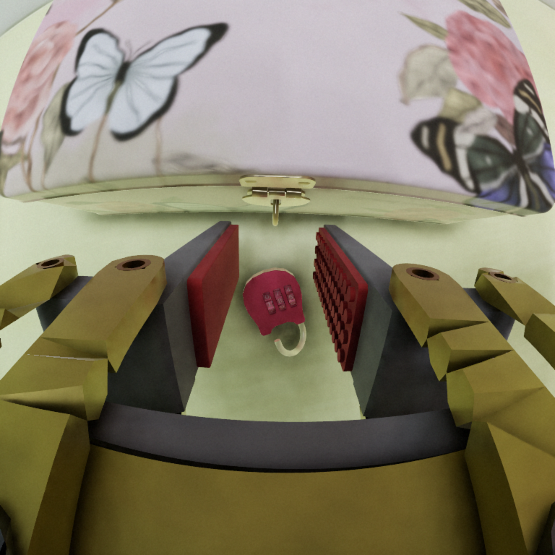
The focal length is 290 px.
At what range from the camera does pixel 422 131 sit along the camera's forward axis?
0.245ft

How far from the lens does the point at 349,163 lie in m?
0.075

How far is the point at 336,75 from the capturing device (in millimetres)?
73

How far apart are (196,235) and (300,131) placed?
0.100 meters

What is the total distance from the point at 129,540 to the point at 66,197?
128 mm

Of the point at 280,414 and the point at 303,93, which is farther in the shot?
the point at 280,414

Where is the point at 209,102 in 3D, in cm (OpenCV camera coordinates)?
(-2.0, -5.2, 7.3)

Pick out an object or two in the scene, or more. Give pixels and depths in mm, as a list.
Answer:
- pink combination padlock (274,289): 148 mm

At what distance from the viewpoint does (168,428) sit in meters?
0.020

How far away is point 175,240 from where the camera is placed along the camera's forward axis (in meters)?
0.158

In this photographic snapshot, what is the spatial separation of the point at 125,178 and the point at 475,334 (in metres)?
0.092

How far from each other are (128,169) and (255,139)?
0.128ft

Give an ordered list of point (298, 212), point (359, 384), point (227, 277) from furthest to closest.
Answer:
point (298, 212)
point (227, 277)
point (359, 384)

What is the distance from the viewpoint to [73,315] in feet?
0.087

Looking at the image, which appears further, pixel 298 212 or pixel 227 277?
pixel 298 212

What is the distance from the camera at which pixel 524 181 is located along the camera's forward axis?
0.077 m

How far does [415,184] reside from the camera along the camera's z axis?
77 mm

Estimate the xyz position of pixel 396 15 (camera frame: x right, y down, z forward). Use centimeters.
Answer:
(4.6, -10.0, 7.0)
